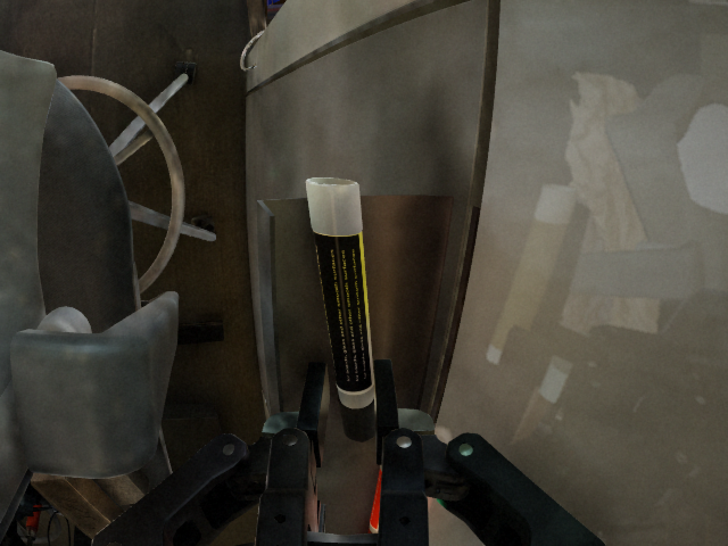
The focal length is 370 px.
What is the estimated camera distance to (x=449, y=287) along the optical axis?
15.6 centimetres

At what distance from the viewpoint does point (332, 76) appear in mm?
259

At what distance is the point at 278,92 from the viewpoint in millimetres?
458

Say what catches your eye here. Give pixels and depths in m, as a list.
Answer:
- gray chair [76, 205]: 0.196 m
- black marker [344, 307]: 0.125 m

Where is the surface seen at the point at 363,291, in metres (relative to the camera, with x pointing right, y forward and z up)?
(0.000, 0.129, -0.007)

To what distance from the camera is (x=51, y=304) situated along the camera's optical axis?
21.0cm

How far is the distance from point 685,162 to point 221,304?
1125 mm

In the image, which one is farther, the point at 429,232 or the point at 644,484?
the point at 429,232

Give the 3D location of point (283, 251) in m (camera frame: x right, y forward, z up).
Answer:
(-0.027, 0.124, 0.007)

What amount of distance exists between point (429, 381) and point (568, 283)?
0.324 ft

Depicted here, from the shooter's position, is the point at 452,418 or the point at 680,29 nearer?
the point at 680,29

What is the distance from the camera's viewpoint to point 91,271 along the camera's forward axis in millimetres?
213

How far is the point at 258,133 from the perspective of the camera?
2.139ft

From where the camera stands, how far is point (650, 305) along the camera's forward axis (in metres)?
0.074

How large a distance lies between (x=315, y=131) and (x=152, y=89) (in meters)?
0.735

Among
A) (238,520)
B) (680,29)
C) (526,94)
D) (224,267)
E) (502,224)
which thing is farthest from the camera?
(238,520)

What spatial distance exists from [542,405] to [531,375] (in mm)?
11

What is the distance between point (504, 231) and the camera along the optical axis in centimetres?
12.3
